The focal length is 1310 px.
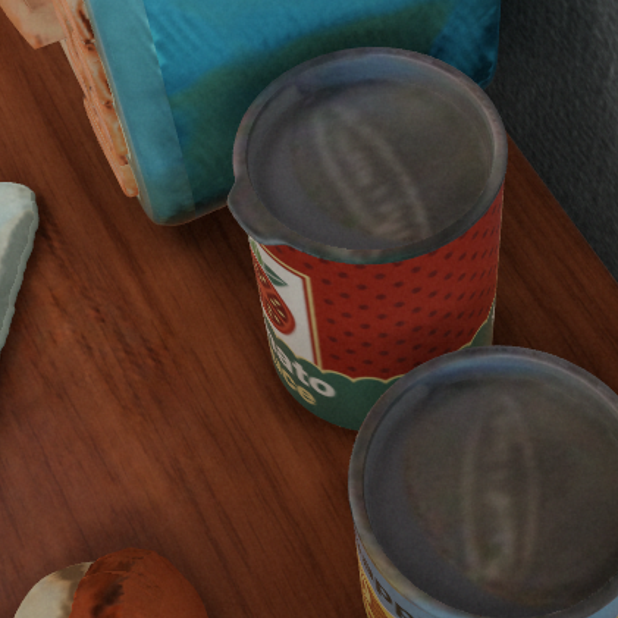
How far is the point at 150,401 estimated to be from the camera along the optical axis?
0.365 meters

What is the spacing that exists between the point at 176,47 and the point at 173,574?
0.403ft

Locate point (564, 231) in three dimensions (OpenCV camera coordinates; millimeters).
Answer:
(75, -23, 384)

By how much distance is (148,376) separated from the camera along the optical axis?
0.369 metres

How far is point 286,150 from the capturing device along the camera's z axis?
31.0cm

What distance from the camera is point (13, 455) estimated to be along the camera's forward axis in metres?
0.359

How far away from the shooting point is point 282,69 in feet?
1.098

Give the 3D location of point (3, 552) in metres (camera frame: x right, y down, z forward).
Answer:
(-0.078, 0.062, 0.344)

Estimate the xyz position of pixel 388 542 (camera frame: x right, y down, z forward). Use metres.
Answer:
(0.017, 0.050, 0.286)

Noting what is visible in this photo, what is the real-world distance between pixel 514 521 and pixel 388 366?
0.179ft

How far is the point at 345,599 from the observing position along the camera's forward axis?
33.1 cm

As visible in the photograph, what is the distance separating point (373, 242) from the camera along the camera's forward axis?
29.4 centimetres

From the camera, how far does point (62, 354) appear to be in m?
0.375

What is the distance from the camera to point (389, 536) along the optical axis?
0.287 m
